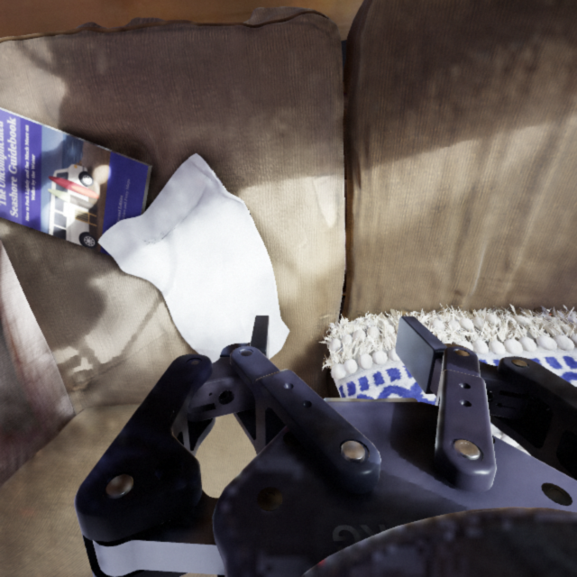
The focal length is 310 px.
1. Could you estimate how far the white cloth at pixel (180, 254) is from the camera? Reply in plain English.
That's 18.6 in.
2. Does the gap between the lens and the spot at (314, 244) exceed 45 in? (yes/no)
no
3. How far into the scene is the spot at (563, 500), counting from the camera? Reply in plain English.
I'd estimate 2.5 in.
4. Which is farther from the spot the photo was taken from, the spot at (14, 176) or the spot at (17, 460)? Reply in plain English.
I think the spot at (17, 460).
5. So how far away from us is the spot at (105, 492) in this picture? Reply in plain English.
2.4 in.
